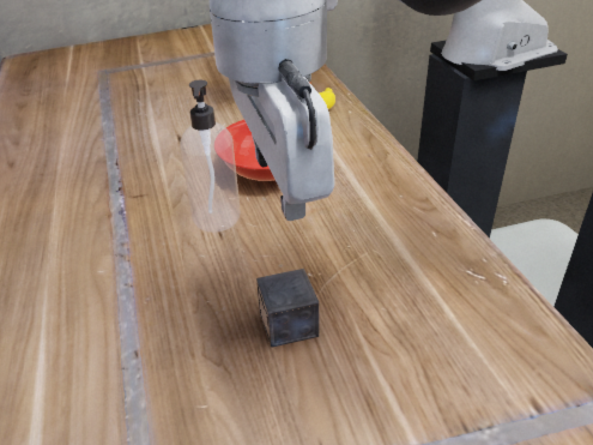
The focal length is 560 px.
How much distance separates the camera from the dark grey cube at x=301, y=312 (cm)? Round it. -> 59
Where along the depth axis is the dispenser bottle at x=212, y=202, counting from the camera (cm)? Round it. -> 73
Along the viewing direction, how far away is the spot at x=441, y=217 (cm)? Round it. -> 78
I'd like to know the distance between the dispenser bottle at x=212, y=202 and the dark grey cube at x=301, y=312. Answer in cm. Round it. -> 22
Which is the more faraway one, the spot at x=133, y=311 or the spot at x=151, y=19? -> spot at x=151, y=19
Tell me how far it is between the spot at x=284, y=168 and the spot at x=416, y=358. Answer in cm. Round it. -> 30
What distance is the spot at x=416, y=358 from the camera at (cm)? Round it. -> 60
